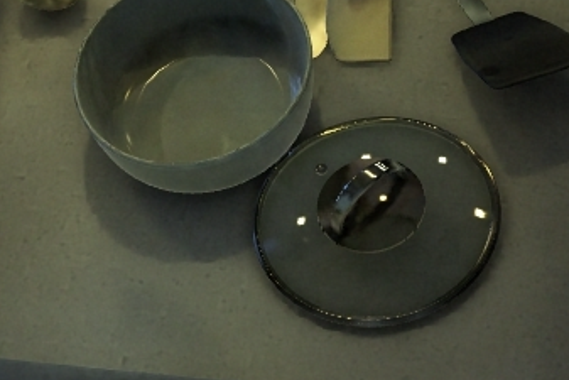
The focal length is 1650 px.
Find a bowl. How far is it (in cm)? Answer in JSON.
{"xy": [195, 112], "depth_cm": 126.9}
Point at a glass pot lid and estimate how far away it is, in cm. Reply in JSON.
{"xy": [333, 235], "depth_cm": 115.1}
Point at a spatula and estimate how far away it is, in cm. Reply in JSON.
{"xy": [482, 44], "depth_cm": 122.5}
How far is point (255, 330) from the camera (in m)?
1.153
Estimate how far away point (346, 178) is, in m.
1.173
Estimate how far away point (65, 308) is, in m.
1.198
